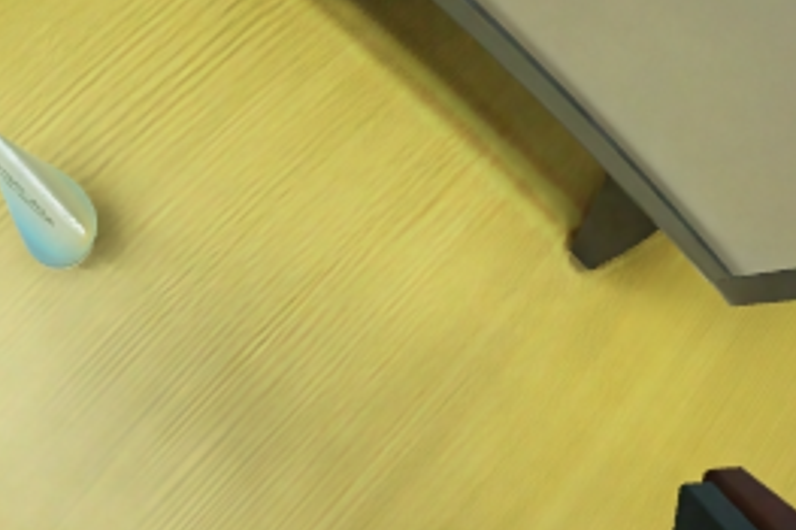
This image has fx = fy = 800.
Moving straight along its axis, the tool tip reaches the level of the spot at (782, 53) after 12.0 cm.
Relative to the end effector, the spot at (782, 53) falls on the right.
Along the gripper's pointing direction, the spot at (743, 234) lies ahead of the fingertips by 18.7 cm.
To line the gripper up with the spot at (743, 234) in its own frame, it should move 14.6 cm to the right and 1.3 cm up.
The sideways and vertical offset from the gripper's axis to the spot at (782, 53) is 12.3 cm to the right and 7.0 cm up.
